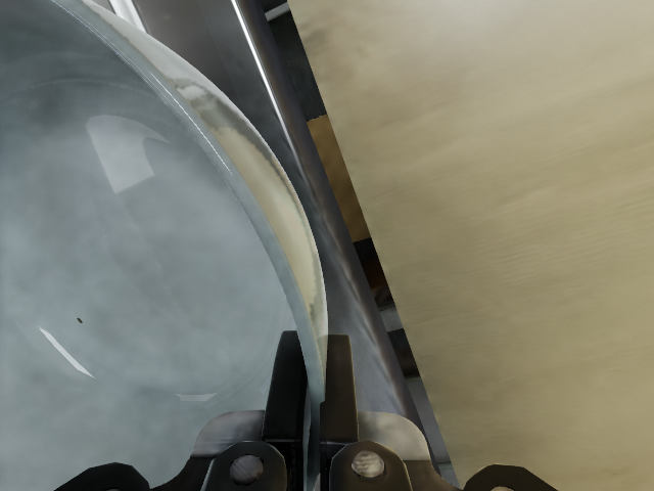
farther from camera: the spot at (402, 268) than the spot at (581, 14)? yep
Work out how much farther the spot at (634, 109) lies from the camera than the spot at (439, 481) does. (Unit: inches) 2.9
How far does the spot at (21, 234) lie from the point of view of this shot, in inches? 6.7
How far into the scene is the spot at (597, 79), counting from the camera, in inches? 5.4
Judge whether the spot at (565, 191) lies more than 10 inches away from the camera. nope
how far apart the spot at (597, 79) and the spot at (581, 14)
(Unit: inches) 0.8
